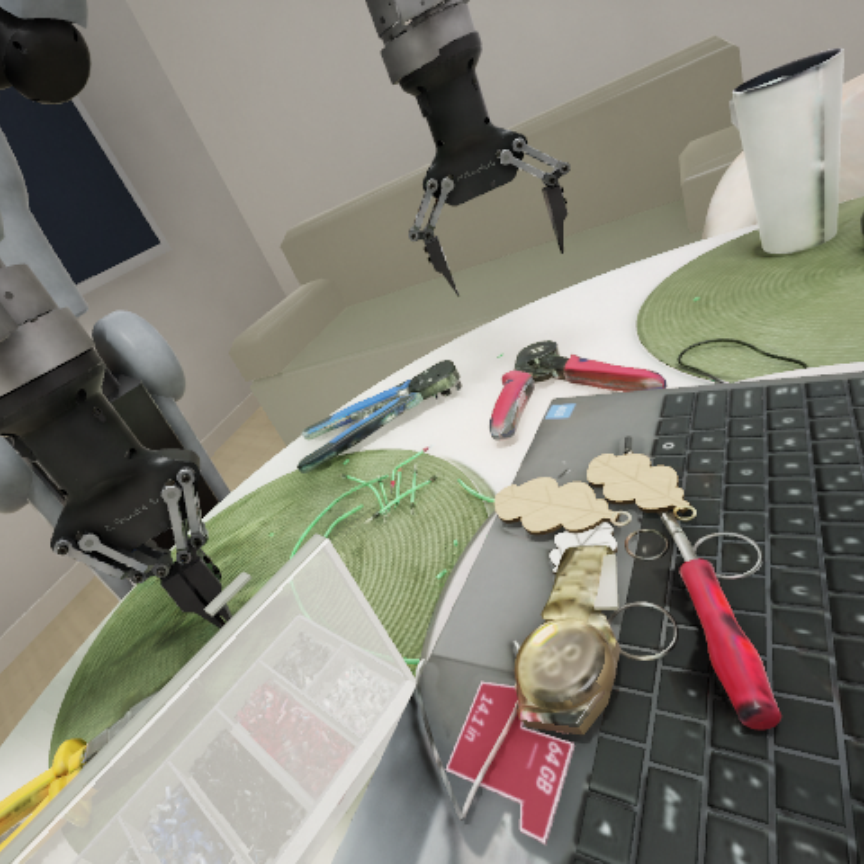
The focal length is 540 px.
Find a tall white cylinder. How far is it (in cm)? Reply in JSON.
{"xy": [805, 121], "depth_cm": 48.1}
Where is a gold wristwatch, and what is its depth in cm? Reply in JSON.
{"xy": [549, 679], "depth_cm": 21.8}
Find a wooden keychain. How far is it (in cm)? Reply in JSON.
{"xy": [544, 499], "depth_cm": 31.8}
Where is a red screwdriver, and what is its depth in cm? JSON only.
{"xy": [722, 636], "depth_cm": 20.5}
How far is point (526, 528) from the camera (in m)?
0.305
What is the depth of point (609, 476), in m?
0.316
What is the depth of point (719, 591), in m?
0.224
